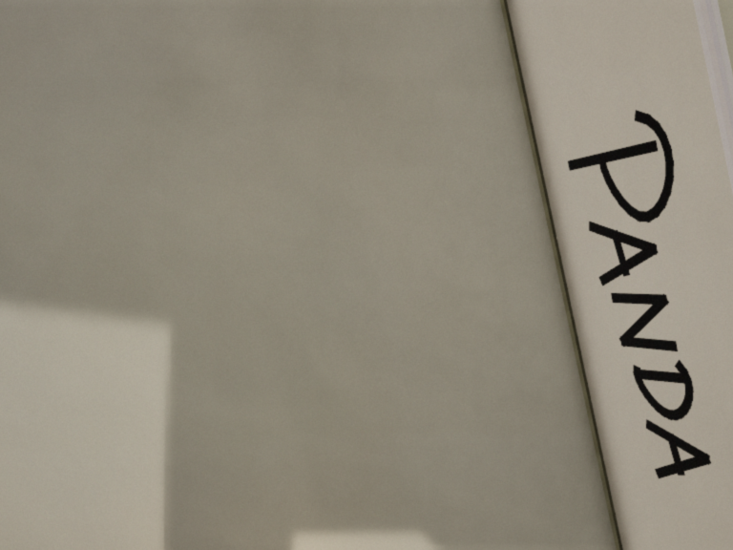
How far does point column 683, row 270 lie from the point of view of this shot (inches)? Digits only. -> 5.9
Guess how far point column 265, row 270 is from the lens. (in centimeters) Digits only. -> 17.7
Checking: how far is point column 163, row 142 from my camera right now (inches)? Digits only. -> 7.0
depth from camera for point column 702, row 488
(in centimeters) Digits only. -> 15.7
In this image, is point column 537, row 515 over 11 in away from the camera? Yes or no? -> no
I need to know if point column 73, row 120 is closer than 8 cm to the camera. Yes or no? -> no
